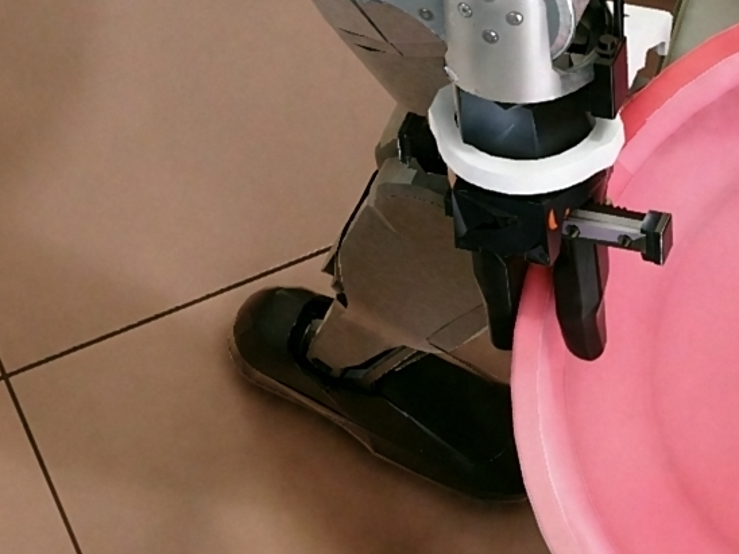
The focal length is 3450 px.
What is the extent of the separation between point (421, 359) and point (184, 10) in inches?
11.32

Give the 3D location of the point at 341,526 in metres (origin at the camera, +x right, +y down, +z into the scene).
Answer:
(-0.016, 0.145, 2.000)

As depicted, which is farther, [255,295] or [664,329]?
[255,295]

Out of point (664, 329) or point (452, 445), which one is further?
point (452, 445)

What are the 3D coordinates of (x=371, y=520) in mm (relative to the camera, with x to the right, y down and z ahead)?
(1, 142, 2002)

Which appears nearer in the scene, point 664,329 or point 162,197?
point 664,329

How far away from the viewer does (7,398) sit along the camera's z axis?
201.7cm

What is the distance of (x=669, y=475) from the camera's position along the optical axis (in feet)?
4.36

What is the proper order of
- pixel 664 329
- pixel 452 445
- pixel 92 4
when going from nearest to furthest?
pixel 664 329, pixel 452 445, pixel 92 4

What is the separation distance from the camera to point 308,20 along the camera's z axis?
2106mm

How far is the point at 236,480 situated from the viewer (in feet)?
6.58

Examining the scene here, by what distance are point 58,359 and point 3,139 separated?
14.3 cm

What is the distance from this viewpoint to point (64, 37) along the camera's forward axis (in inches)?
82.49

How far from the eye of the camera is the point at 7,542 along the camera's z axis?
1.99 meters

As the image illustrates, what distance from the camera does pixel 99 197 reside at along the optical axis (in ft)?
6.76

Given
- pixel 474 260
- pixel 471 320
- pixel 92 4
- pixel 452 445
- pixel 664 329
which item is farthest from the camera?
pixel 92 4

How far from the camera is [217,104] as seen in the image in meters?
2.08

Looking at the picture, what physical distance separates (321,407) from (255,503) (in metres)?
0.07

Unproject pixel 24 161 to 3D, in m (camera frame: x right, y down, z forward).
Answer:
(-0.206, -0.069, 2.067)

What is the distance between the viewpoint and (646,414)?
1329 mm

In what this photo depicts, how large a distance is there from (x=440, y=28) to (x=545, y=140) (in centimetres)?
5.6

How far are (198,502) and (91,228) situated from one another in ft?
0.59

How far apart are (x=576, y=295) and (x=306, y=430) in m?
0.80
